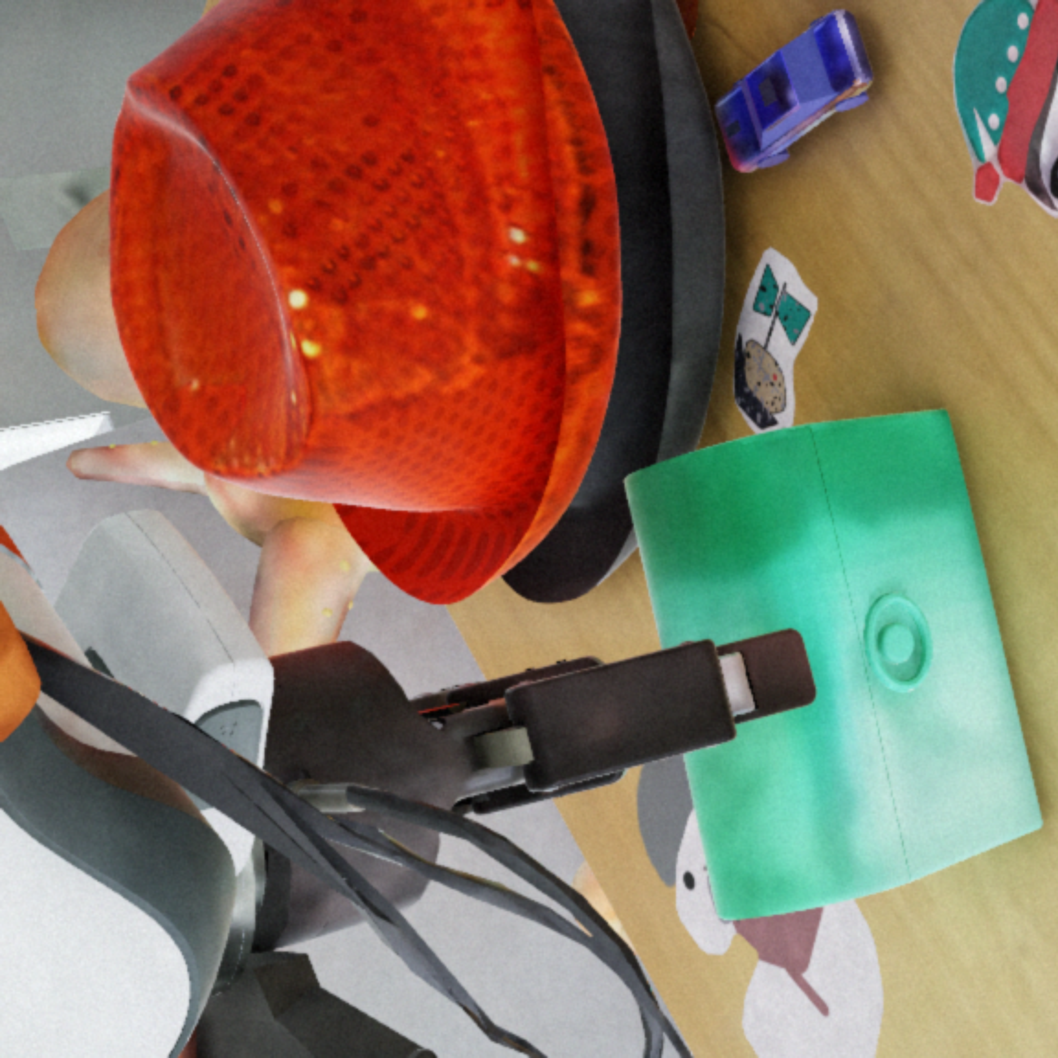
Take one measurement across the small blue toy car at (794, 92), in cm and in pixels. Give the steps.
True size ≈ 2.5 cm
Endpoints: (769, 57), (817, 124)
Apparent size = √((817 - 769)² + (124 - 57)²) = 82 px
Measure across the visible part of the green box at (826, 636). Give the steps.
True size ≈ 13.4 cm
Endpoints: (780, 429), (884, 890)
Apparent size = √((884 - 780)² + (890 - 429)²) = 473 px
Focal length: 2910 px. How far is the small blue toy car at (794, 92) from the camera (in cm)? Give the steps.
Depth = focal length · true size / apparent size = 2910 · 2.5 / 82 = 88.7 cm
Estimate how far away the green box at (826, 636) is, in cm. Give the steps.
Depth = focal length · true size / apparent size = 2910 · 13.4 / 473 = 82.4 cm
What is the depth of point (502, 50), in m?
0.924
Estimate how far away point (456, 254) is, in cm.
90.9
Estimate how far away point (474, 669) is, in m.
2.039
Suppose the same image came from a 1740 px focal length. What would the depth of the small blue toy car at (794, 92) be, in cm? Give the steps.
Depth = focal length · true size / apparent size = 1740 · 2.5 / 82 = 53.0 cm
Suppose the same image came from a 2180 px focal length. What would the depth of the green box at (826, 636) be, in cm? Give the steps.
Depth = focal length · true size / apparent size = 2180 · 13.4 / 473 = 61.8 cm
